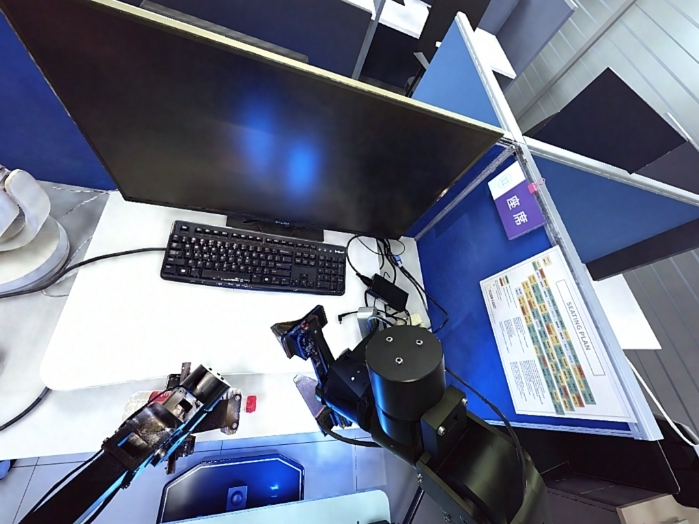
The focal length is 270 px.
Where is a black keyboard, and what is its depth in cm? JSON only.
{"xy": [307, 260], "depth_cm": 73.6}
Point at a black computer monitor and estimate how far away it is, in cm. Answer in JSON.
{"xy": [303, 133], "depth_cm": 41.6}
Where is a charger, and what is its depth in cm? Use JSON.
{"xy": [392, 298], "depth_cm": 78.6}
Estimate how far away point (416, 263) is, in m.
0.978
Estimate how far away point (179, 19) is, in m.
0.542
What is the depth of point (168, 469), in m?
0.441
